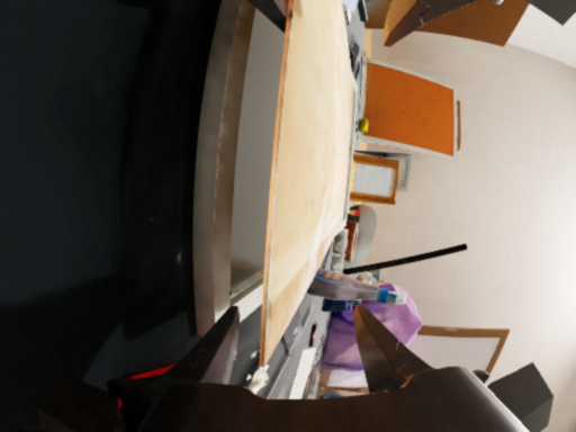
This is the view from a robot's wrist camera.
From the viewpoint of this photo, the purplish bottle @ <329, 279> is forty-six centimetres away.
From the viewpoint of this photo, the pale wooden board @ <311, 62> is fourteen centimetres away.
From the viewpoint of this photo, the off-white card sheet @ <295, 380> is fifty-four centimetres away.
